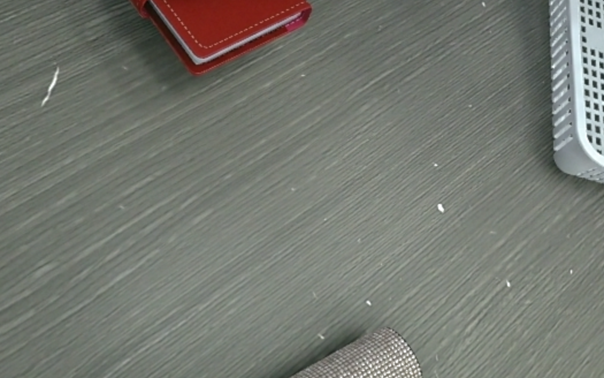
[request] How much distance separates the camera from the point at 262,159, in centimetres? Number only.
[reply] 36.2
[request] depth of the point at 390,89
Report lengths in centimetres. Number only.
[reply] 40.6
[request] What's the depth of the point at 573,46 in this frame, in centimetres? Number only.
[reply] 40.8
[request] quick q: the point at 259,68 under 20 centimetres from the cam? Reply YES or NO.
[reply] NO
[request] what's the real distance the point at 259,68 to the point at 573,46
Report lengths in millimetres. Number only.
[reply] 210
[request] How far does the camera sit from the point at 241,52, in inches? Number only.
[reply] 13.1
